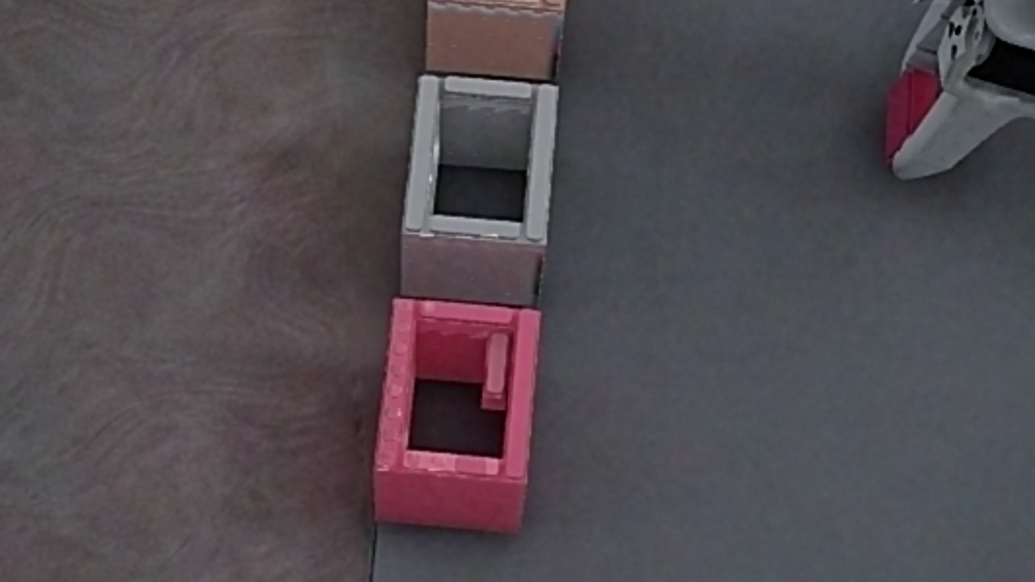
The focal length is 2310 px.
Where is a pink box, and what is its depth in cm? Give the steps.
Location: (502, 336)
Edges: (445, 527), (464, 303)
Size in the image = √((464 − 445)² + (527 − 303)²) = 225 px
Real size ≈ 7.6 cm
Depth = focal length × real size / size in the image = 2310 × 7.6 / 225 = 78.0 cm
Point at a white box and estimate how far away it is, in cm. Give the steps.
Location: (461, 127)
Edges: (468, 300), (487, 80)
Size in the image = √((487 − 468)² + (300 − 80)²) = 221 px
Real size ≈ 7.7 cm
Depth = focal length × real size / size in the image = 2310 × 7.7 / 221 = 80.5 cm
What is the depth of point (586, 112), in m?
0.846
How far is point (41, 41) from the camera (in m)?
0.856
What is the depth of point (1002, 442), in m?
0.798
